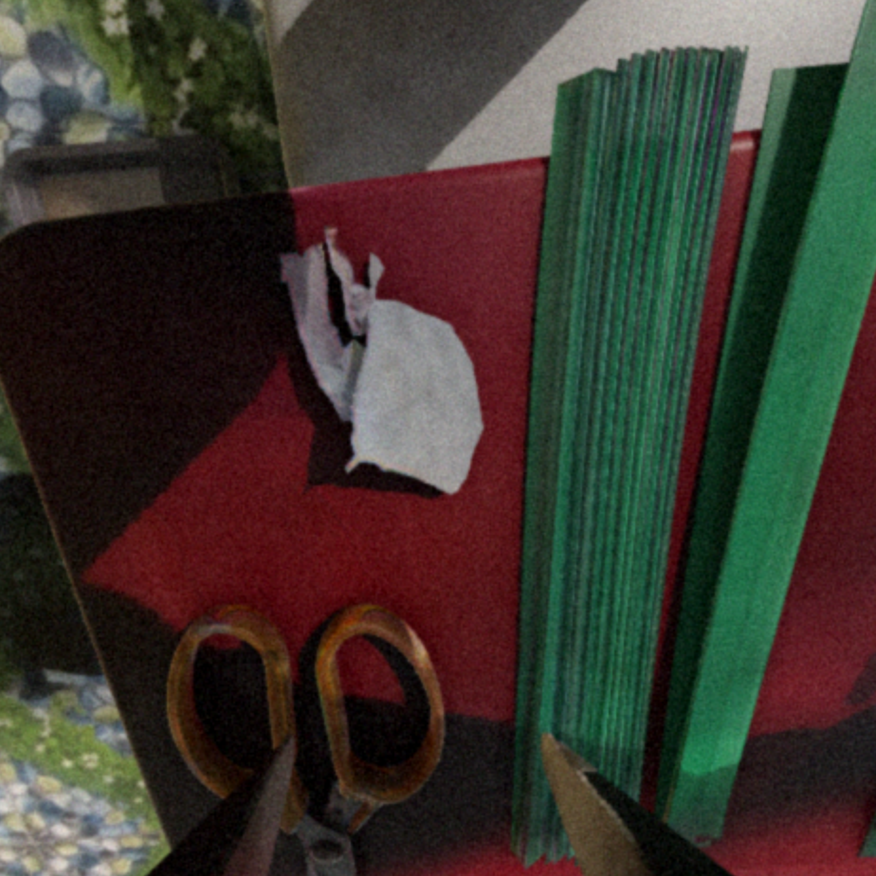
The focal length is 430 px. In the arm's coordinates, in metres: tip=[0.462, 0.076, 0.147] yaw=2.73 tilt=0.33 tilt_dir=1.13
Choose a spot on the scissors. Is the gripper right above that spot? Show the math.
Scissors: pixel (347, 791)
Where the gripper would land: (404, 485)
Gap right in the image ≈ -0.023 m
Gap up in the image ≈ -0.130 m
Image right, in the arm's axes = (cos(yaw), sin(yaw)) = (cos(2.73), sin(2.73)) = (-0.916, 0.400)
Image up, in the arm's axes = (-sin(yaw), cos(yaw)) = (-0.400, -0.916)
Move = gap right × image right + gap up × image up = -0.023 × (-0.916, 0.400) + (-0.130) × (-0.400, -0.916) = (0.073, 0.110) m
Goal = tip + move = (0.462, 0.076) + (0.073, 0.110) = (0.535, 0.186) m
Length of the move = √(0.073² + 0.110²) = 0.132 m
Lined up (within 0.02 m)? 0.132 ≥ 0.02, so no
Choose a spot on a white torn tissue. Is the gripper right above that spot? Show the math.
White torn tissue: pixel (399, 423)
Where the gripper would land: (404, 485)
Gap right in the image ≈ -0.003 m
Gap up in the image ≈ 0.026 m
Image right, in the arm's axes = (cos(yaw), sin(yaw)) = (cos(2.73), sin(2.73)) = (-0.916, 0.400)
Image up, in the arm's axes = (-sin(yaw), cos(yaw)) = (-0.400, -0.916)
Move = gap right × image right + gap up × image up = -0.003 × (-0.916, 0.400) + 0.026 × (-0.400, -0.916) = (-0.008, -0.025) m
Goal = tip + move = (0.462, 0.076) + (-0.008, -0.025) = (0.454, 0.051) m
Length of the move = √((-0.008)² + (-0.025)²) = 0.026 m
Lined up (within 0.02 m)? 0.026 ≥ 0.02, so no
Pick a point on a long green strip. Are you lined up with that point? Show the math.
Long green strip: pixel (748, 630)
Where the gripper would land: (404, 485)
Gap right in the image ≈ 0.127 m
Gap up in the image ≈ -0.057 m
Image right, in the arm's axes = (cos(yaw), sin(yaw)) = (cos(2.73), sin(2.73)) = (-0.916, 0.400)
Image up, in the arm's axes = (-sin(yaw), cos(yaw)) = (-0.400, -0.916)
Move = gap right × image right + gap up × image up = 0.127 × (-0.916, 0.400) + (-0.057) × (-0.400, -0.916) = (-0.094, 0.103) m
Goal = tip + move = (0.462, 0.076) + (-0.094, 0.103) = (0.368, 0.179) m
Length of the move = √((-0.094)² + 0.103²) = 0.139 m
Lined up (within 0.02 m)? 0.139 ≥ 0.02, so no
